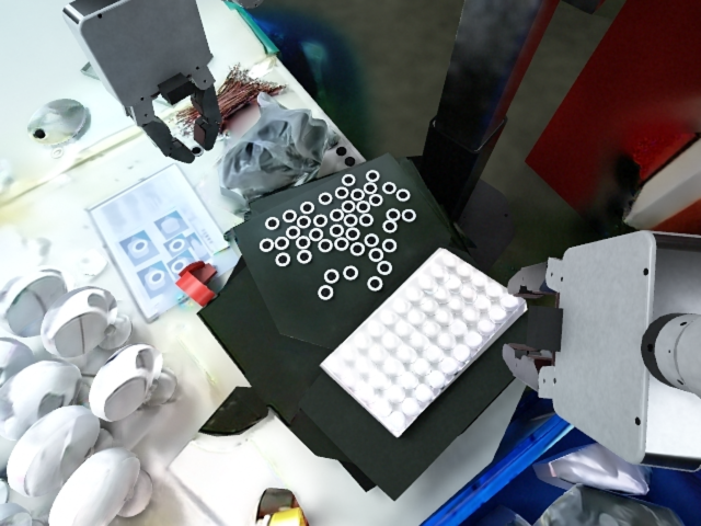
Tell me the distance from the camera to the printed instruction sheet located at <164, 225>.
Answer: About 0.847 metres
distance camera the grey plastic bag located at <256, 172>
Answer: About 0.801 metres
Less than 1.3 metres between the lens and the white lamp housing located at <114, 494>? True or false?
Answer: True
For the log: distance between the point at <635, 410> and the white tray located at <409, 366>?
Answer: About 0.375 metres
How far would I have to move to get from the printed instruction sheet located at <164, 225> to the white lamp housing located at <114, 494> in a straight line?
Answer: About 0.498 metres
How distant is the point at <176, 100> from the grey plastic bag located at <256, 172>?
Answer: About 0.234 metres
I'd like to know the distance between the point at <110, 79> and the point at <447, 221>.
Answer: About 0.586 metres
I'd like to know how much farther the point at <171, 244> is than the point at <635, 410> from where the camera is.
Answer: About 0.574 metres
